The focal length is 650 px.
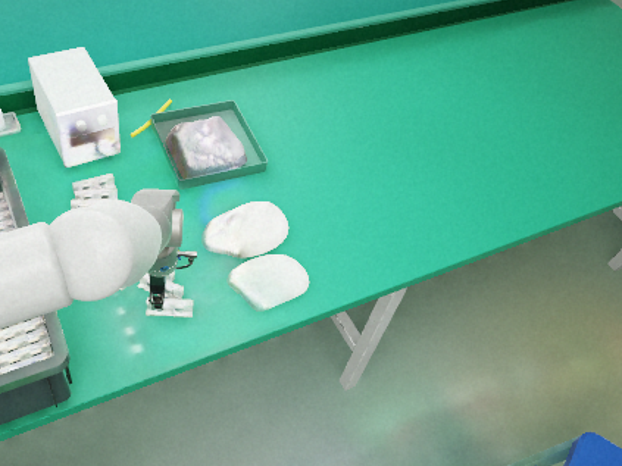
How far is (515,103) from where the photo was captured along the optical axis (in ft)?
6.044

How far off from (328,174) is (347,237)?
0.624 ft

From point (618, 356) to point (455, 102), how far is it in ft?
3.697

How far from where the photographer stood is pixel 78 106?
1314mm

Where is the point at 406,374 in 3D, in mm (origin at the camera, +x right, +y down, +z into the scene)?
(302, 450, 2093)

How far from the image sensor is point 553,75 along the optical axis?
77.16 inches

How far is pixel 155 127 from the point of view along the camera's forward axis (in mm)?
1498

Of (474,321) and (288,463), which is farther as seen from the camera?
(474,321)

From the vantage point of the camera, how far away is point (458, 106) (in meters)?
1.790

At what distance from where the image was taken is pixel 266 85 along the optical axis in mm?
1707

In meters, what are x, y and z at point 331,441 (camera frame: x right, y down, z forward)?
(0.059, 0.612, 1.904)

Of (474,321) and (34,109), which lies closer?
(34,109)

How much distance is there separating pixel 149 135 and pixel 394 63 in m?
0.753

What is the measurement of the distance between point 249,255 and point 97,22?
32.09 inches

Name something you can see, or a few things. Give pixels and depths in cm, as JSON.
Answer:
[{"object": "white box", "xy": [90, 112], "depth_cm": 132.3}]

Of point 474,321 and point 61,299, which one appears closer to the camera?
point 61,299

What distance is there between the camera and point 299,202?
146.9 cm

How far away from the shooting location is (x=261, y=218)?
1394 millimetres
